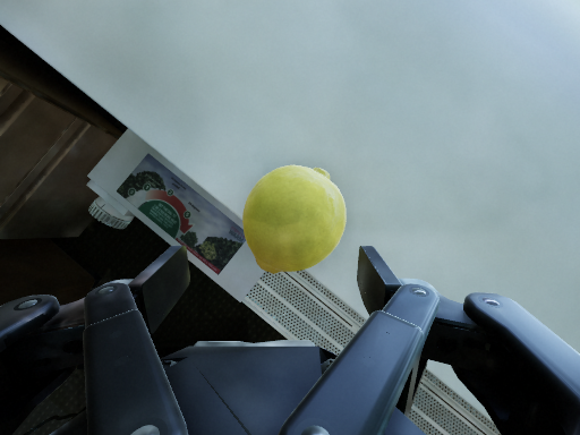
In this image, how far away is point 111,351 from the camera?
51mm

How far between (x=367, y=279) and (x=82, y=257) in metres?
1.21

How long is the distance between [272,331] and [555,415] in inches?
38.75

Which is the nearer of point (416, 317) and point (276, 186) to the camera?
point (416, 317)

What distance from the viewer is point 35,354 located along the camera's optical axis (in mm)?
71

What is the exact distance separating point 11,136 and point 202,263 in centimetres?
53.6

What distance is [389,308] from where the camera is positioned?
0.229 feet

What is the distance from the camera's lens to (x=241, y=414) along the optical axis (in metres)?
0.04

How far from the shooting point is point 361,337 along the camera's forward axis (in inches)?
2.15

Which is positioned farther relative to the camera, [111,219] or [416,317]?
[111,219]

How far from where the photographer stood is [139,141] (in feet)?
1.24

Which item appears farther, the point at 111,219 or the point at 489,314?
the point at 111,219

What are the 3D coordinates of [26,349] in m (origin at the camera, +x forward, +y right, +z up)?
(0.070, -0.074, -0.037)

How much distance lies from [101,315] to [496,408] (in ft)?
0.36

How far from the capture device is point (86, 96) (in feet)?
3.33

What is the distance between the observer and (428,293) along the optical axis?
0.08 m

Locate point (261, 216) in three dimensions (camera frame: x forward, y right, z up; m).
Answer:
(0.142, -0.017, 0.000)
